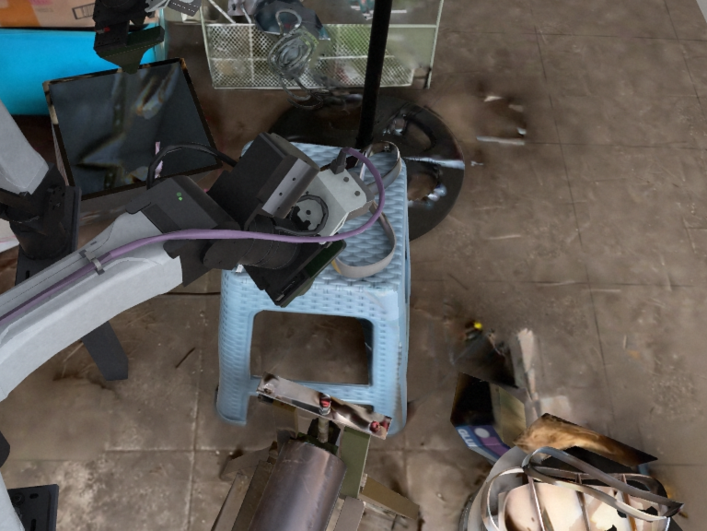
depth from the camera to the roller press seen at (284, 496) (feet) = 3
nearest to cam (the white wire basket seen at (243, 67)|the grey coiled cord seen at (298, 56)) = grey coiled cord
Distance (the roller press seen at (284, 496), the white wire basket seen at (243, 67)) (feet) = 4
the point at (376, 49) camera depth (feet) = 5
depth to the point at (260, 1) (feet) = 6
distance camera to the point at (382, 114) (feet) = 6
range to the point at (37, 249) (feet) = 3
